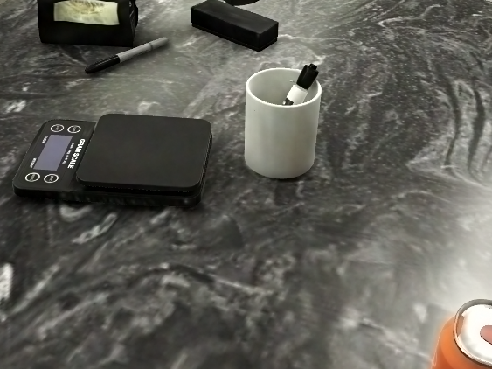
Q: So how long's the black rectangular block located at [244, 25]? No need to be exact.
A: 0.13 meters
Q: Tell me how long the black scale located at [61, 172] is, end to end. No need to be exact.
A: 0.20 meters
